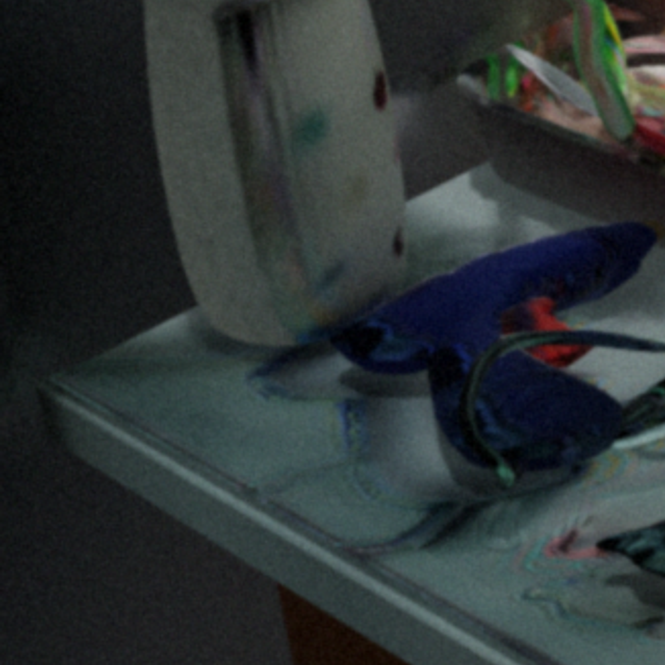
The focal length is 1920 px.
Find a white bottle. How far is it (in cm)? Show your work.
Location: (315, 249)
Opposite edges: (157, 148), (393, 111)
Apparent span = √((393 - 157)² + (148 - 111)²) = 239 px
Actual span ≈ 8.0 cm
Distance = focal length × actual span / apparent span = 1920 × 8.0 / 239 = 64.3 cm
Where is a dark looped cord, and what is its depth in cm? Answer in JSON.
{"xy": [468, 398], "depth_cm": 55.1}
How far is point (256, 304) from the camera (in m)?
0.653
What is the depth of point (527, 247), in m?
0.665
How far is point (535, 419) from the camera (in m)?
0.580
